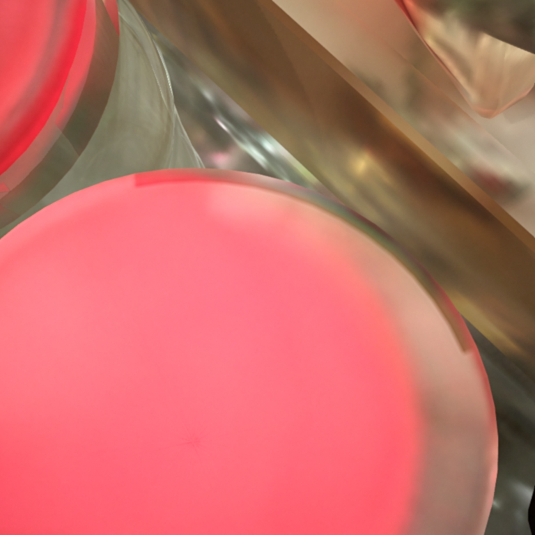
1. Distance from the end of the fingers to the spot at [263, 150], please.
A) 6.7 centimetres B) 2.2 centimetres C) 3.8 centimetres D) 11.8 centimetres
D) 11.8 centimetres
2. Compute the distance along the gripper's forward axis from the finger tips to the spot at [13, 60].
0.7 centimetres.
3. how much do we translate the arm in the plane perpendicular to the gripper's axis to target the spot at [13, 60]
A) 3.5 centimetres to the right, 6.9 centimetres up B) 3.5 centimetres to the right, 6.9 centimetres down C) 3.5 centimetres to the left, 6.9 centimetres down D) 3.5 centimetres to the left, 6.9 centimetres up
D) 3.5 centimetres to the left, 6.9 centimetres up
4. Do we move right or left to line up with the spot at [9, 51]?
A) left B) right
A) left
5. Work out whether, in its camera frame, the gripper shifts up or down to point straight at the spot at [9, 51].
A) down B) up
B) up
